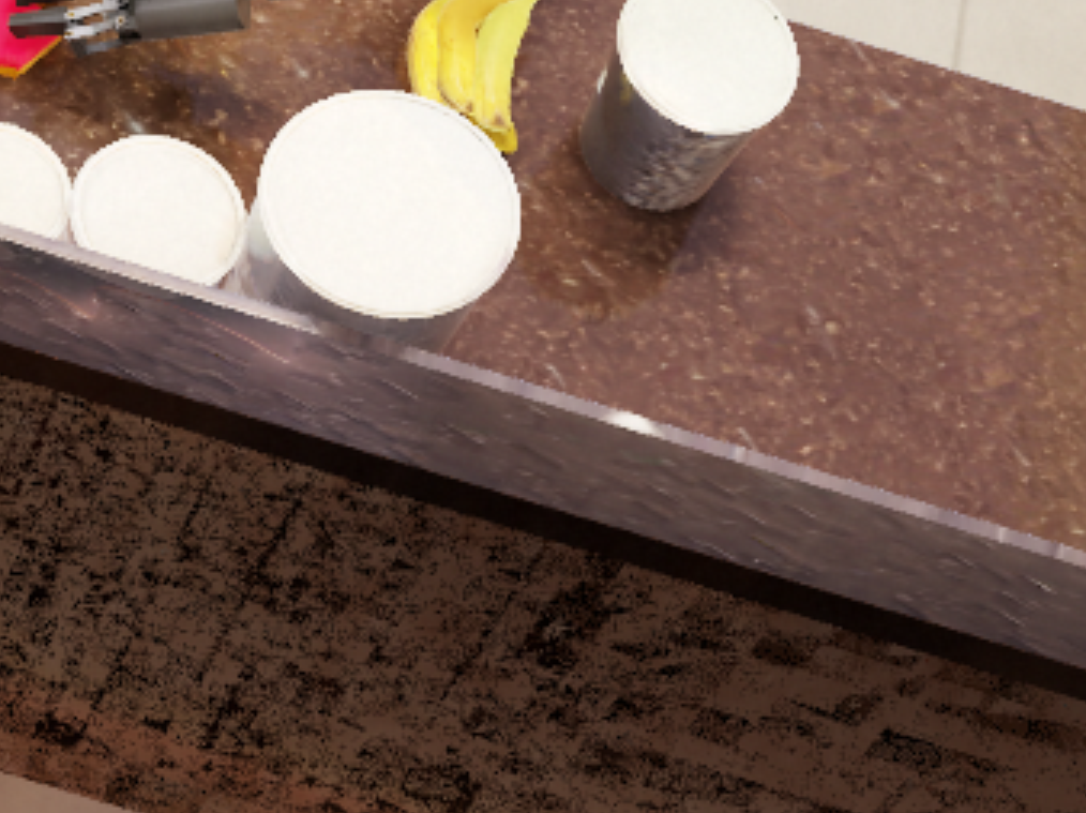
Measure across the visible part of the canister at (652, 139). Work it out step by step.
Actual span ≈ 13.2 cm
Opposite edges: (588, 101), (715, 178)
Apparent span = √((715 − 588)² + (178 − 101)²) = 149 px
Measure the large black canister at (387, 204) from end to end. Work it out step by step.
Actual span ≈ 22.3 cm
Opposite edges: (260, 204), (520, 204)
Apparent span = 520 − 260 = 260 px
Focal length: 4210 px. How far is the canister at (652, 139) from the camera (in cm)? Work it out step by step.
Depth = focal length × actual span / apparent span = 4210 × 13.2 / 149 = 373.0 cm
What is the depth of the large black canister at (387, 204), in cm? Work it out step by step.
Depth = focal length × actual span / apparent span = 4210 × 22.3 / 260 = 361.1 cm
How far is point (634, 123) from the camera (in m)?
3.695
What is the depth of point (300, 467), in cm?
363.4
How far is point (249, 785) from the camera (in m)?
4.237
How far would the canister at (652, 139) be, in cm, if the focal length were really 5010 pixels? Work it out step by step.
Depth = focal length × actual span / apparent span = 5010 × 13.2 / 149 = 443.8 cm
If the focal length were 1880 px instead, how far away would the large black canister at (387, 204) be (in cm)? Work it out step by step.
Depth = focal length × actual span / apparent span = 1880 × 22.3 / 260 = 161.2 cm
